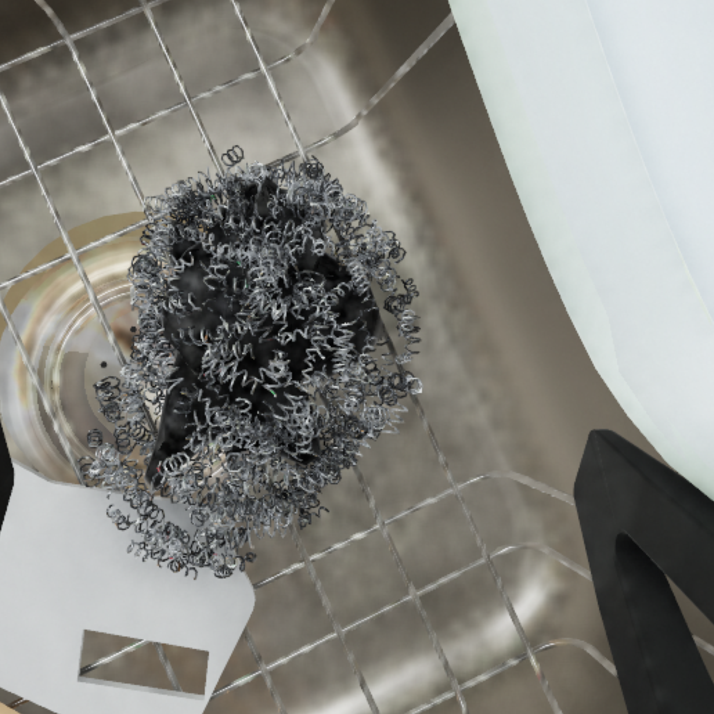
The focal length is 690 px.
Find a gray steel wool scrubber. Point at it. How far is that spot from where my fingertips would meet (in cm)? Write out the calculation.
Where the fingertips would meet: at (293, 452), depth: about 10.9 cm
Gray steel wool scrubber: at (234, 335), depth: about 16.4 cm
Ahead = object depth - fingertip depth = 16.4 - 10.9 = 5.5 cm
Right of the fingertips: about -1.4 cm
Down from the fingertips: about -1.3 cm
Distance = sqrt(ahead^2 + right^2 + down^2) = sqrt(5.5^2 + (-1.4)^2 + (-1.3)^2) = 5.8 cm
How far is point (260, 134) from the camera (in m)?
0.259
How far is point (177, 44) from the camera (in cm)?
25.5
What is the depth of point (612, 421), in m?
0.191
